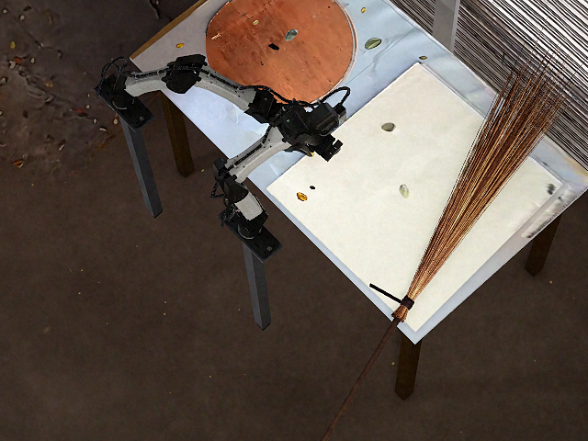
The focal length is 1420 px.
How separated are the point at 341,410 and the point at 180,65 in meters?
1.11

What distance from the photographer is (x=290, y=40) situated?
4572 mm

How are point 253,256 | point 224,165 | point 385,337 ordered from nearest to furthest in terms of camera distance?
1. point 224,165
2. point 385,337
3. point 253,256

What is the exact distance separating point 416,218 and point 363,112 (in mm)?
396

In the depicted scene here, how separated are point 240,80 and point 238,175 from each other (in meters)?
0.74

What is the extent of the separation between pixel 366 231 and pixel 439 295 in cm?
29.9

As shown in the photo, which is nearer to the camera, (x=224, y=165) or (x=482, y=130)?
(x=224, y=165)

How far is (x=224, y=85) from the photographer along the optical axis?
414.7 cm

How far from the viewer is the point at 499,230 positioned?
428.3 cm

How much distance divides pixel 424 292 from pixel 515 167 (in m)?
0.48

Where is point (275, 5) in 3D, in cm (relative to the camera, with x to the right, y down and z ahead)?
(-6.1, -70.2, 462.8)

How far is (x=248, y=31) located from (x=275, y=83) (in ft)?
0.69

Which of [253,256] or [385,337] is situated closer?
[385,337]

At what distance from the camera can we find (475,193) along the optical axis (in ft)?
13.94

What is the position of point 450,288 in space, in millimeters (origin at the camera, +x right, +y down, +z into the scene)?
(465, 203, 4211)

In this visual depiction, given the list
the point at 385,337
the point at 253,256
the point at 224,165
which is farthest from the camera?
the point at 253,256

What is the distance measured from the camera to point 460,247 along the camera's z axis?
4.26 metres

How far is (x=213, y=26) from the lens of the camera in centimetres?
460.2

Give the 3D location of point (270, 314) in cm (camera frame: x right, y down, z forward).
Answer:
(-8.2, 33.1, 499.1)

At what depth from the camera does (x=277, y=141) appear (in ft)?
12.57

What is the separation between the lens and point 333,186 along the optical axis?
171.48 inches

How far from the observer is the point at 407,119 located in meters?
4.44
